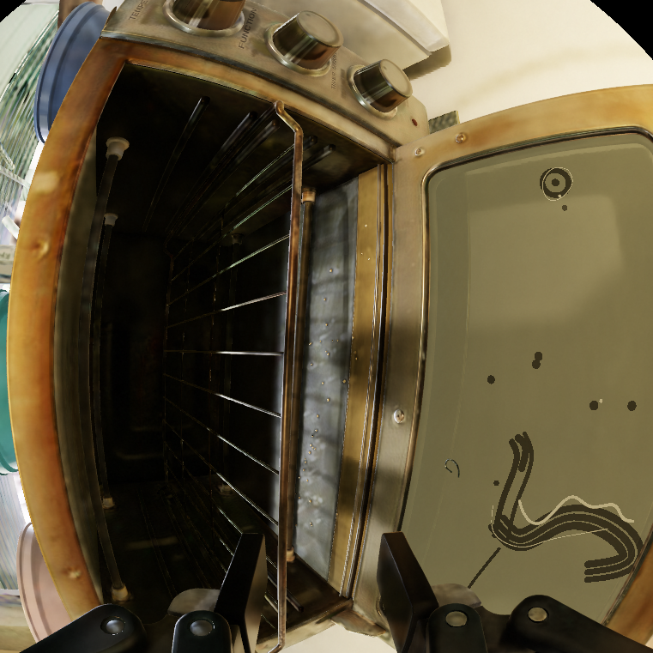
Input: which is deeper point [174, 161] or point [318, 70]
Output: Point [174, 161]
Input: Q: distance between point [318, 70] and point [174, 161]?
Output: 0.110 m
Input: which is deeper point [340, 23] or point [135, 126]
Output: Point [340, 23]
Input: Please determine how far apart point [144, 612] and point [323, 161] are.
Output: 0.340 m
